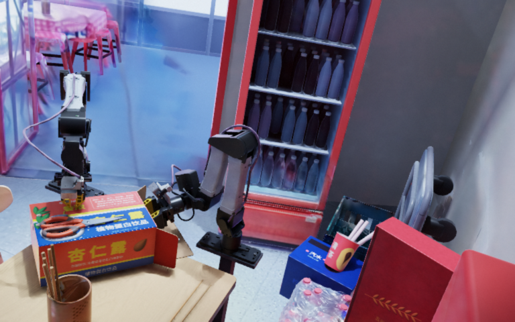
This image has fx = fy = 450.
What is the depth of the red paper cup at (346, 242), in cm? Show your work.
Physical span ≈ 26.5 cm
Opposite edges: (327, 265), (366, 220)
Apparent span = √((366 − 327)² + (265 − 220)²) = 60 px
Distance from the camera = focal length × physical span ÷ apparent span = 450 × 26.5 ÷ 60 = 198.8 cm
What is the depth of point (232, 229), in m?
1.464
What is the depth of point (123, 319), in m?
1.188
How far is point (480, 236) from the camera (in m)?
1.739
